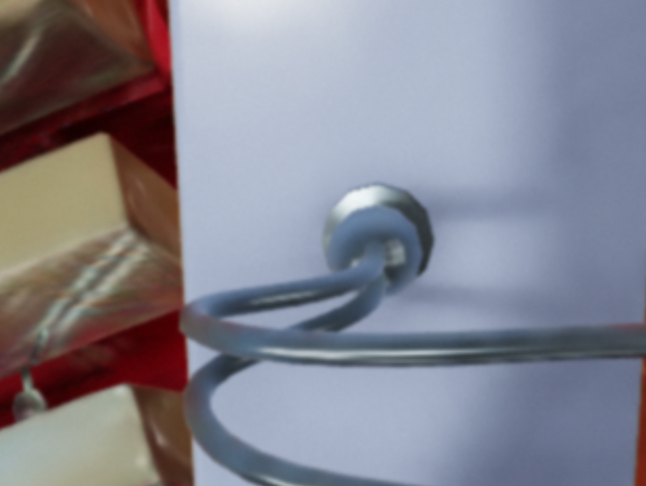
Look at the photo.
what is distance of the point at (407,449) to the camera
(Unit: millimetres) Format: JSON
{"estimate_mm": 87}

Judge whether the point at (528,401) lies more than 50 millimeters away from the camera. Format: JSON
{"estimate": true}

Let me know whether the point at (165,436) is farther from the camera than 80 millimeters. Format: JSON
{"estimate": true}

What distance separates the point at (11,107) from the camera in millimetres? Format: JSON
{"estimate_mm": 178}

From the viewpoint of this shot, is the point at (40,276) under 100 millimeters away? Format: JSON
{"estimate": false}

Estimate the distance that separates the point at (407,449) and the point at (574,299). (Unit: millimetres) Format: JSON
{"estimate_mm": 17}

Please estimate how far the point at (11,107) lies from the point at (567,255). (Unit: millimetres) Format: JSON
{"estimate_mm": 117}

